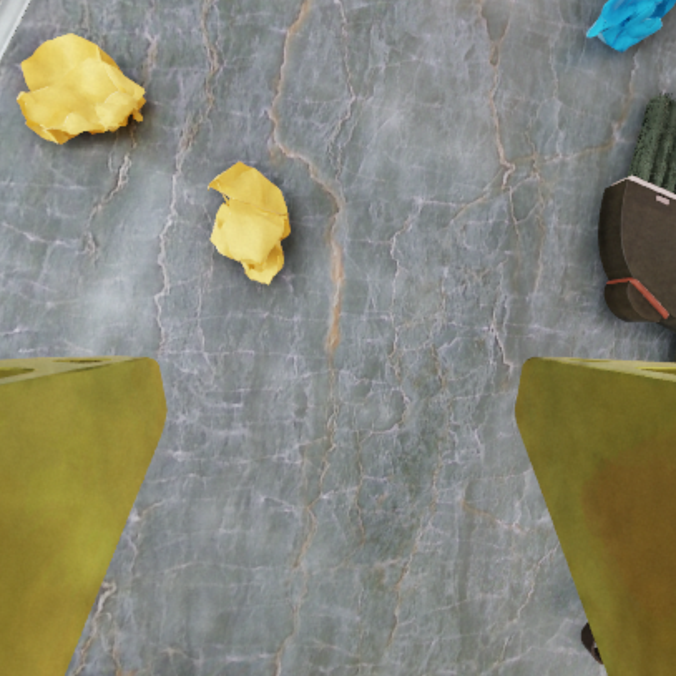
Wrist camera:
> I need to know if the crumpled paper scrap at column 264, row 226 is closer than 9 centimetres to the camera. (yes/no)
No.
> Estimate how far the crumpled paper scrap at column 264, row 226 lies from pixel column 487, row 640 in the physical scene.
Straight line: 24.2 centimetres.
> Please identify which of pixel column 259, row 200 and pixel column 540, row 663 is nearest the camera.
Pixel column 259, row 200 is nearer.
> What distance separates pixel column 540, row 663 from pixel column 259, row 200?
Roughly 28.5 centimetres.
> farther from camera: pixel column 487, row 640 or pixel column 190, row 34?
It would be pixel column 487, row 640.
